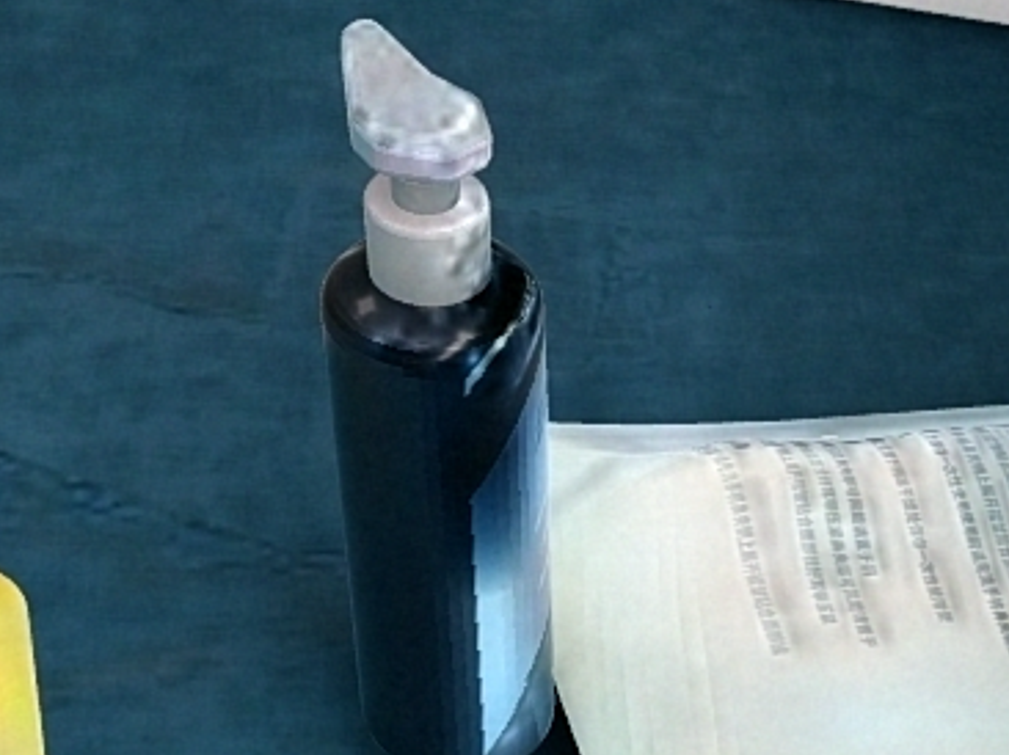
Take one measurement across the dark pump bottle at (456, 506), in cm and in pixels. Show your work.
Actual size ≈ 4.4 cm
Edges: (342, 510), (548, 504)
Apparent size = √((548 − 342)² + (510 − 504)²) = 206 px
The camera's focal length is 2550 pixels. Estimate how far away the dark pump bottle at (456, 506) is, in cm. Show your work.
Distance = focal length × actual size / apparent size = 2550 × 4.4 / 206 = 54.5 cm
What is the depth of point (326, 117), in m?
0.793
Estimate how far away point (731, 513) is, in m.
0.602
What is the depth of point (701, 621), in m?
0.578
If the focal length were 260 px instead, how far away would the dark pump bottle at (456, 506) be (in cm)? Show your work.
Distance = focal length × actual size / apparent size = 260 × 4.4 / 206 = 5.6 cm
